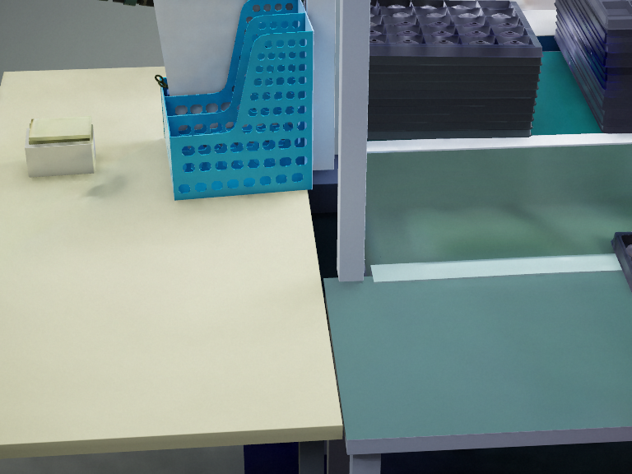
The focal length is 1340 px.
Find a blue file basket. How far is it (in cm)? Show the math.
Location: (272, 84)
Endpoints: (235, 37), (247, 194)
Size in the image = √((247 − 235)² + (194 − 37)²) = 157 px
Real size ≈ 28.4 cm
Distance = focal length × real size / size in the image = 1340 × 28.4 / 157 = 242.4 cm
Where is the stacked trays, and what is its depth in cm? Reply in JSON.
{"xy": [411, 71], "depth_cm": 250.7}
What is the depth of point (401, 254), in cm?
223.8
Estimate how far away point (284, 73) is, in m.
2.269
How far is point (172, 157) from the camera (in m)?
2.318
